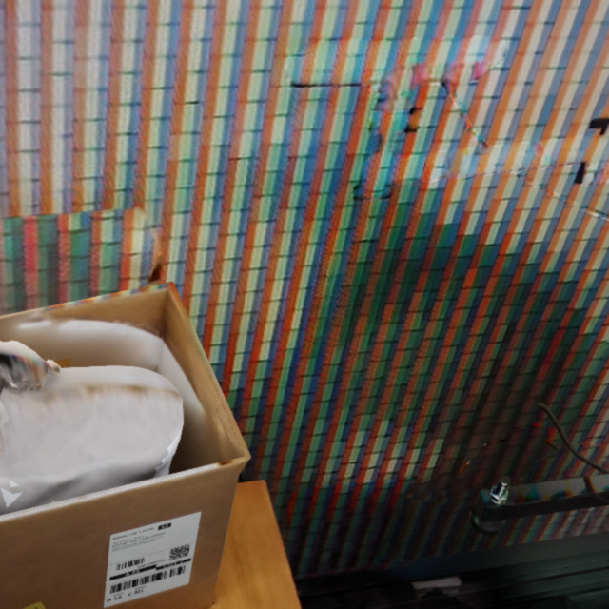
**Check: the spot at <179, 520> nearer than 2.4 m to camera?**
yes

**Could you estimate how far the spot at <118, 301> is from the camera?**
1.36 m

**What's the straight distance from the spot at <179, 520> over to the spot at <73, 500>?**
0.14 m

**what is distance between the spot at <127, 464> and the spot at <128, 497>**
0.05 m

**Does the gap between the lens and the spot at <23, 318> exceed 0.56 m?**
yes

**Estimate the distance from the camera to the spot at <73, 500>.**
1.15 m

